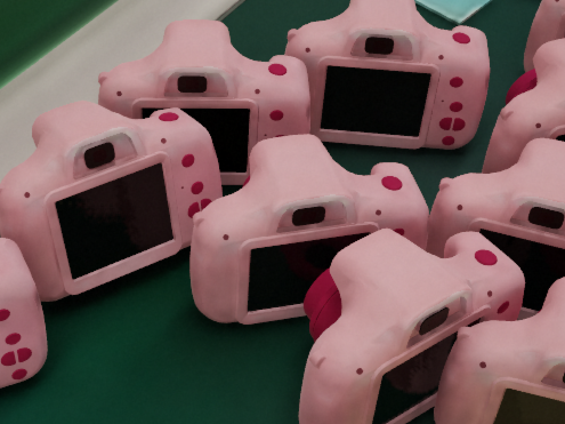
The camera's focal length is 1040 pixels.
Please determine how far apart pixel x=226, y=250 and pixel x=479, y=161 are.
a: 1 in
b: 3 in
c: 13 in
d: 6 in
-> d
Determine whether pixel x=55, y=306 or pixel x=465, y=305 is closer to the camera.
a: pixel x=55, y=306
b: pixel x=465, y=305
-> b
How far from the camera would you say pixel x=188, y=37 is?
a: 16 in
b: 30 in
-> a
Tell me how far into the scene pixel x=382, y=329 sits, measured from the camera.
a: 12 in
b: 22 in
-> a
